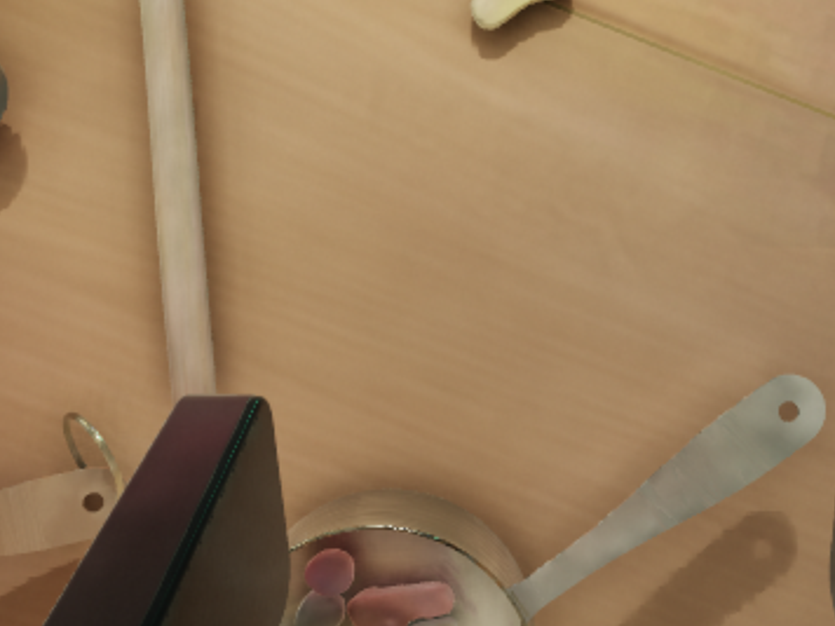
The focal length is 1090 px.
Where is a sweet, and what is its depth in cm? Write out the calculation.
Position in the image: (383, 603)
Edge pixels: (349, 615), (452, 605)
Size in pixels = √((452 − 349)² + (615 − 605)²) = 103 px
True size ≈ 2.9 cm
Distance from the camera = focal length × true size ÷ size in pixels = 1090 × 2.9 ÷ 103 = 30.7 cm
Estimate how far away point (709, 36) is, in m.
0.327
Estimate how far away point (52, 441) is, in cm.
31.8
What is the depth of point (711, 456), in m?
0.286
